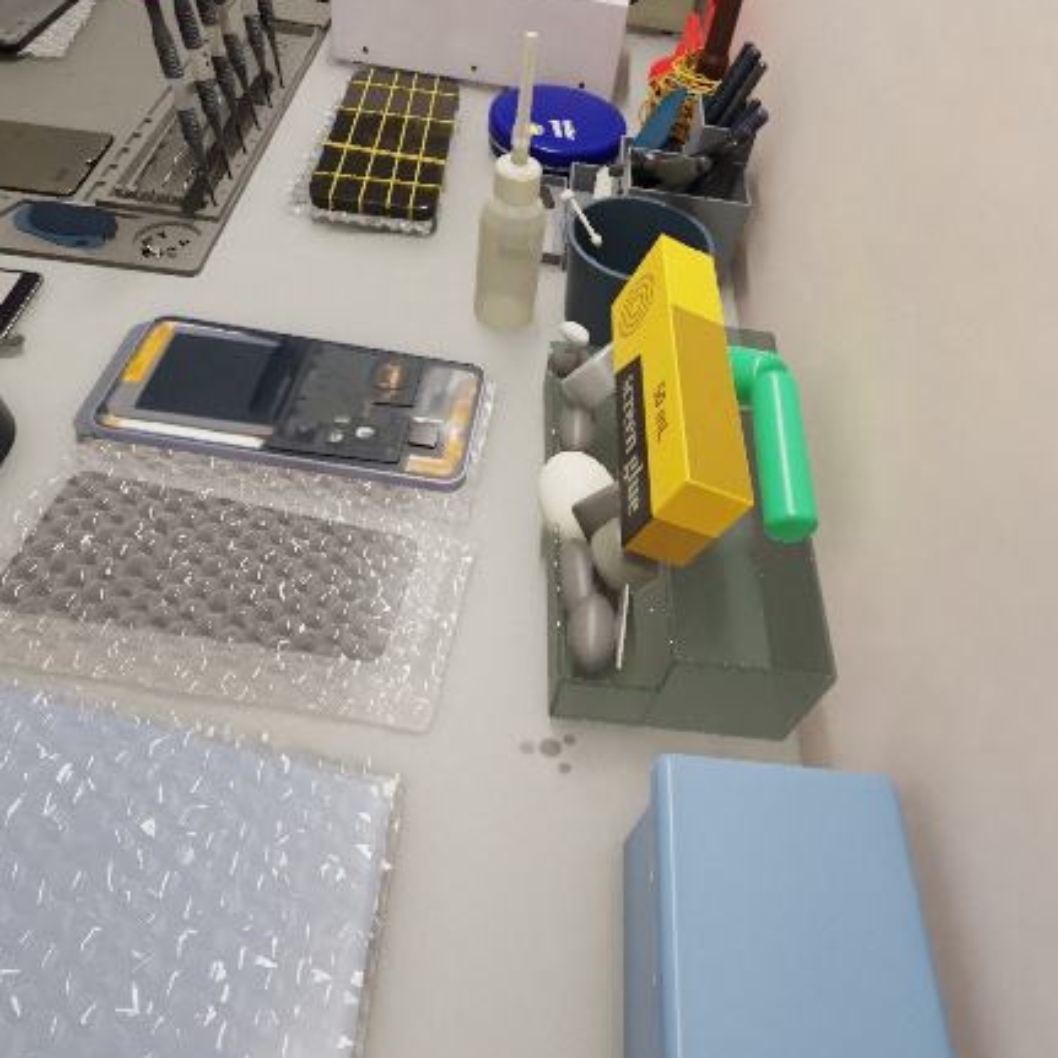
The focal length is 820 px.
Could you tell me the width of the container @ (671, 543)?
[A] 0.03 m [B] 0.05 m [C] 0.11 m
C

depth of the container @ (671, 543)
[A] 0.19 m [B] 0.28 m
B

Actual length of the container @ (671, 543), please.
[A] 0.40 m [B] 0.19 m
B

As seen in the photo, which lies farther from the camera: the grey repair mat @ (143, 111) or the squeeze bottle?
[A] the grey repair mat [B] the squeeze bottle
A

